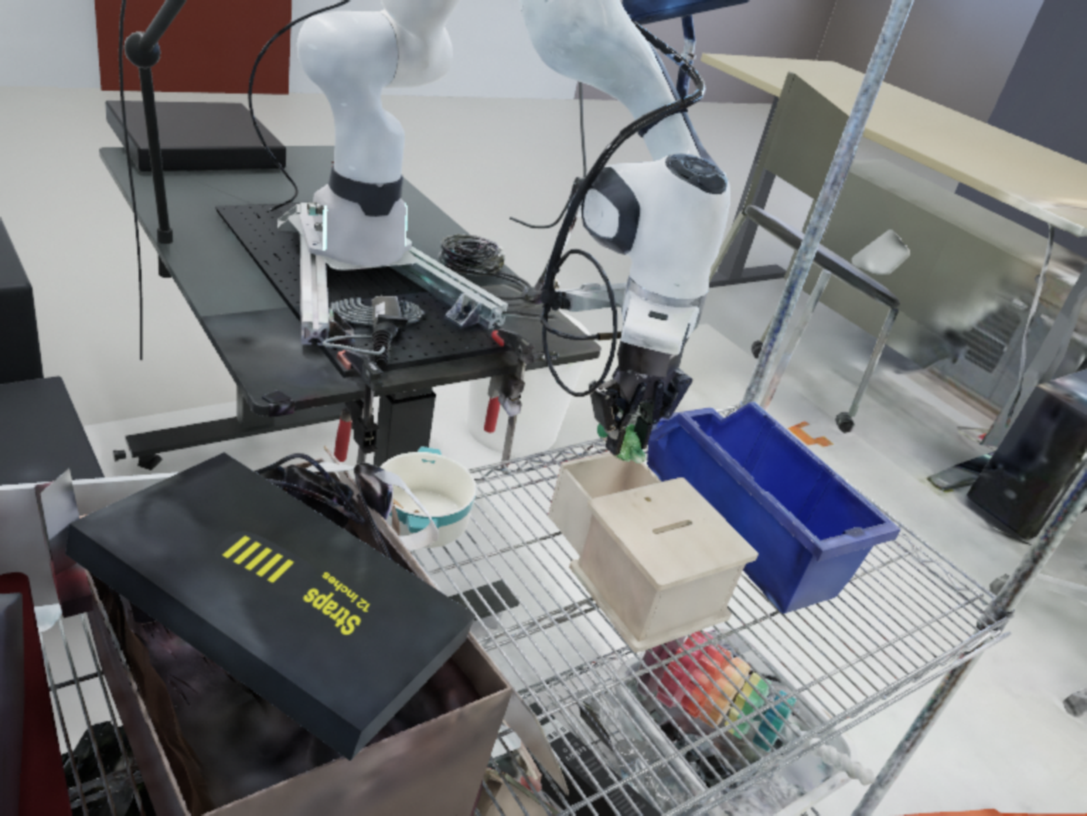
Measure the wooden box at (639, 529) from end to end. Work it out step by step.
Real size ≈ 26.0 cm
Opposite edges: (584, 457), (713, 625)
Size in the image = √((713 − 584)² + (625 − 457)²) = 212 px
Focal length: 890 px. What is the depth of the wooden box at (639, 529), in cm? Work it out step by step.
Distance from the camera = focal length × real size ÷ size in the image = 890 × 26.0 ÷ 212 = 109.2 cm
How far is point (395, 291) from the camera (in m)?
1.548
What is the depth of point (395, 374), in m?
1.346
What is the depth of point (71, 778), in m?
0.888
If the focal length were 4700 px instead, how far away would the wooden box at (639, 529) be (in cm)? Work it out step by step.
Distance from the camera = focal length × real size ÷ size in the image = 4700 × 26.0 ÷ 212 = 576.4 cm
